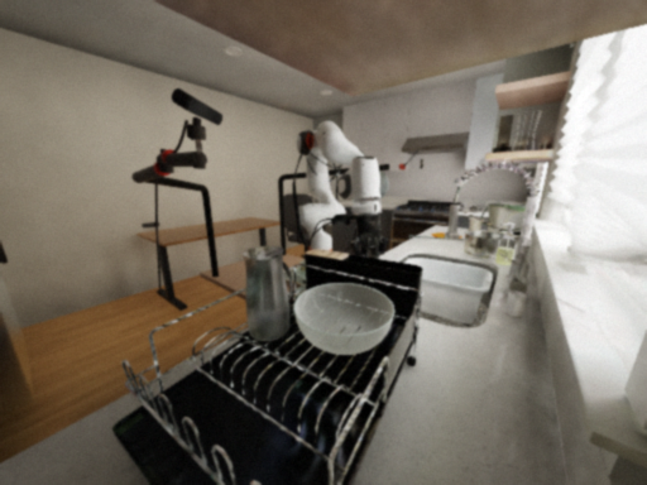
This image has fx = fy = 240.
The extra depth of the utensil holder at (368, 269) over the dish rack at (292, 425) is 229 mm.
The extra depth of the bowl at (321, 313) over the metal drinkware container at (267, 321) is 80 mm.
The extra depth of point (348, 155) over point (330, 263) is 306 mm.
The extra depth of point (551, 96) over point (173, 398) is 1028 mm.
